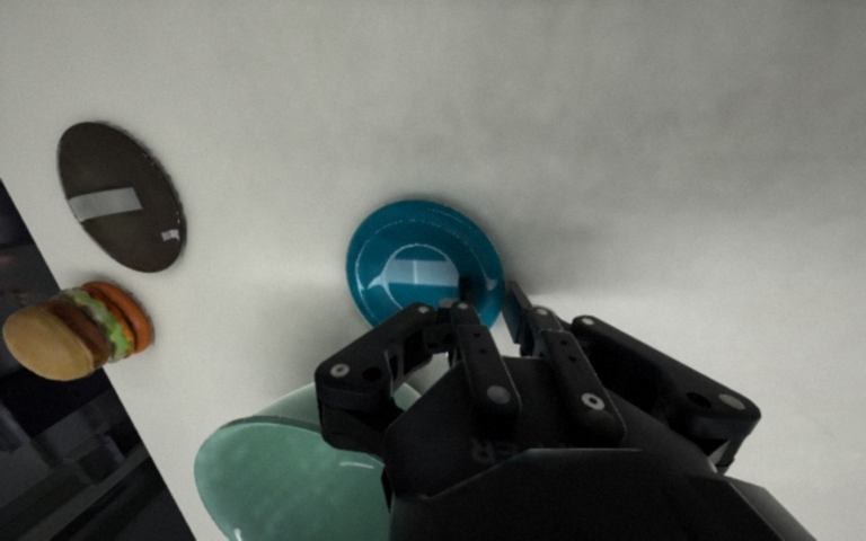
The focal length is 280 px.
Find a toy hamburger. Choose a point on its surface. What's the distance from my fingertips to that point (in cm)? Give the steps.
Where the fingertips would meet: at (485, 293), depth ≈ 17.4 cm
Toy hamburger: at (74, 330), depth ≈ 22.2 cm
Forward = object depth − fingertip depth = 22.2 − 17.4 = 4.8 cm
Right of the fingertips ≈ -31.9 cm
Down from the fingertips ≈ 3.4 cm
Total distance = √(forward² + right² + down²) = √(4.8² + (-31.9)² + 3.4²) = 32.4 cm
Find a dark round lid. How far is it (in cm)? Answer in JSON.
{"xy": [97, 161], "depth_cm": 19.9}
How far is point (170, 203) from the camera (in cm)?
20.3
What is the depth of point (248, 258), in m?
0.212
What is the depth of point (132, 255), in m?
0.226
